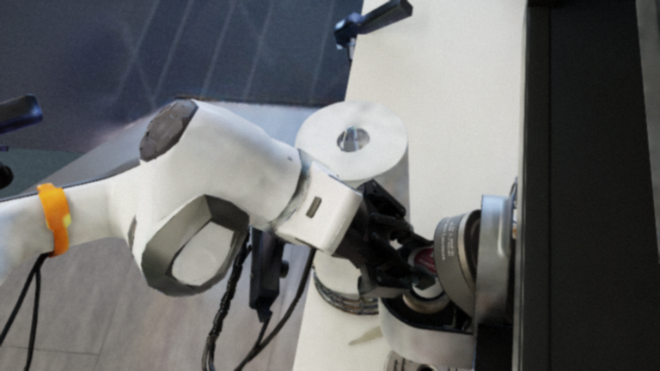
Could you estimate how far the paper towel holder at (325, 296) is from the camera in cm? Just the number.

130

For this image, is the camera closer to pixel (441, 111) or not, when compared with pixel (377, 370)? True or false?

false

Determine the distance from the paper towel holder at (325, 296) to pixel (377, 370). (Unit: cm) Just the number.

15

